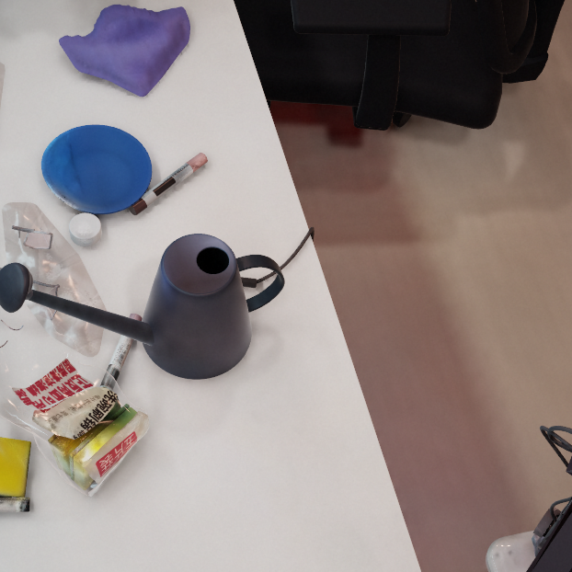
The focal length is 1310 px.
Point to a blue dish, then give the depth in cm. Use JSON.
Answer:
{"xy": [87, 171], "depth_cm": 186.8}

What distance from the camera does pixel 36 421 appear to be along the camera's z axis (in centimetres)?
154.6

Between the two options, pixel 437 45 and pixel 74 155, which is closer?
pixel 74 155

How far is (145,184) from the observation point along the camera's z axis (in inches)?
72.42

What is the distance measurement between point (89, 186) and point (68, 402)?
15.68 inches

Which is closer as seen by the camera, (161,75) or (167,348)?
(167,348)

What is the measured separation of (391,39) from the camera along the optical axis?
93.33 inches

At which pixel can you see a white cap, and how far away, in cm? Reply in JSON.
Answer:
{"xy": [82, 229], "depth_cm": 179.4}

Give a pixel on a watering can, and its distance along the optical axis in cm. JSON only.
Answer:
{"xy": [202, 338], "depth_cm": 164.3}

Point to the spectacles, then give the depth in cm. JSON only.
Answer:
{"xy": [40, 237], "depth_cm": 173.3}

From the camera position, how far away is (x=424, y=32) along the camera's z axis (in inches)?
91.29

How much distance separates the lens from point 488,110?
2571 millimetres

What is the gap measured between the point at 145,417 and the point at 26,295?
0.228m

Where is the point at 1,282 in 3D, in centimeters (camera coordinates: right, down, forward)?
(-32.6, -0.4, 150.2)

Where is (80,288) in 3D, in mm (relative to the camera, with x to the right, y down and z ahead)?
(-276, 3, 1761)

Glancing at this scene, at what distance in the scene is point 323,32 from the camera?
2.299m

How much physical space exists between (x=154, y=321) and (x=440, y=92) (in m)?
1.080

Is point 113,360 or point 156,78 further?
point 156,78

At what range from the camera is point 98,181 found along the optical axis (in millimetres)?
1860

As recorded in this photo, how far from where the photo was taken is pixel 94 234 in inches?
70.52

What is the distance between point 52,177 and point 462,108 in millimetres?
1002

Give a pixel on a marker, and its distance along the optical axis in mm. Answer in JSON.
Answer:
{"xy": [4, 508], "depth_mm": 1582}

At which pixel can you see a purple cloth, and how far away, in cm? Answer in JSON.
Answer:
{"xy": [135, 62], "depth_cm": 196.3}
